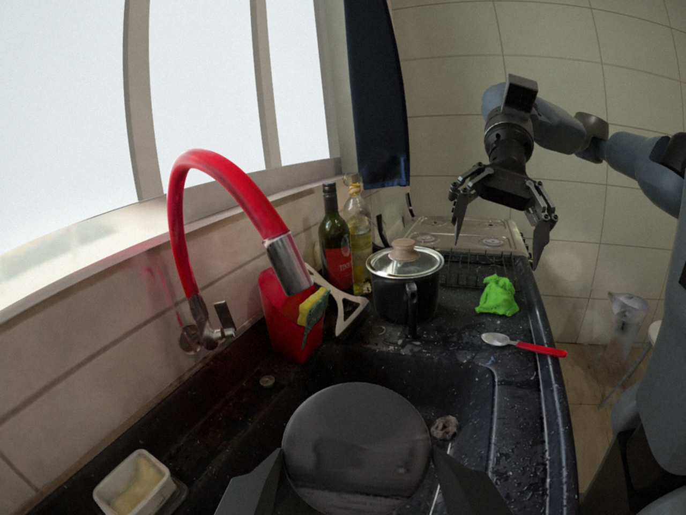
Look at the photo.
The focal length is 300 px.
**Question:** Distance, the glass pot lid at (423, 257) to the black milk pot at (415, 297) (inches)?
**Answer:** Roughly 4.6 in in a straight line.

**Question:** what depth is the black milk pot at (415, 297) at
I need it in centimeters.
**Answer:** 55.5 cm or so.

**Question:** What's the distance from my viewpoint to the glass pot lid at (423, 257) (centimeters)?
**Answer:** Roughly 63.5 cm.

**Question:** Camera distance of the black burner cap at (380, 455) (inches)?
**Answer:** Estimated at 4.5 in.

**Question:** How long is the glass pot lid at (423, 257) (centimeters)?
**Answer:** It measures roughly 17.1 cm.

